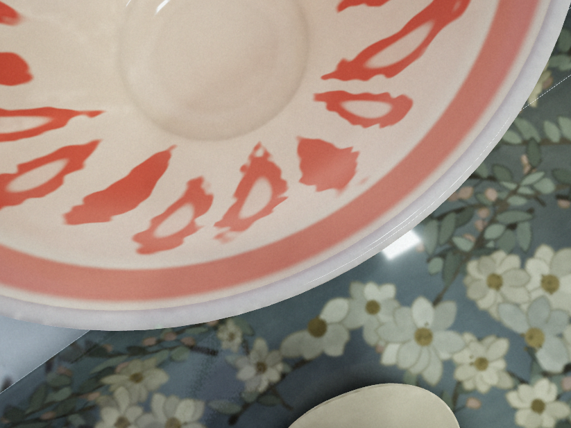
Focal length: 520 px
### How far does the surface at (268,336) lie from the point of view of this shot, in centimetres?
11.7

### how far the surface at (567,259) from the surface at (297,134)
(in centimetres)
6.5

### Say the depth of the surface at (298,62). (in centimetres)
12.3

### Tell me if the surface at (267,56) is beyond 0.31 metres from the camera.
nope

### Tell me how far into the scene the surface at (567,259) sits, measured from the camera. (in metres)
0.113

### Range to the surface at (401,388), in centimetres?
9.6

